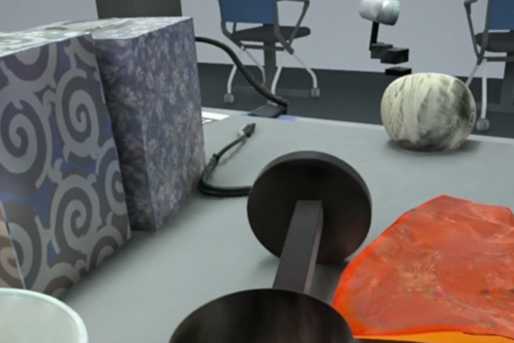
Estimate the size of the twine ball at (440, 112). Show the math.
Real span ≈ 8.6 cm
Opposite edges: (381, 112), (475, 112)
Apparent span = 475 - 381 = 94 px
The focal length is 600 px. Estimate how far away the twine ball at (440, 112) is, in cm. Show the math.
Depth = focal length × real span / apparent span = 600 × 8.6 / 94 = 54.9 cm
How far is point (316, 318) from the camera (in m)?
0.250
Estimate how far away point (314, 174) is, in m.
0.330
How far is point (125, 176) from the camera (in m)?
0.401
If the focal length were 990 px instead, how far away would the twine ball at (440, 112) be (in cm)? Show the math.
Depth = focal length × real span / apparent span = 990 × 8.6 / 94 = 90.6 cm
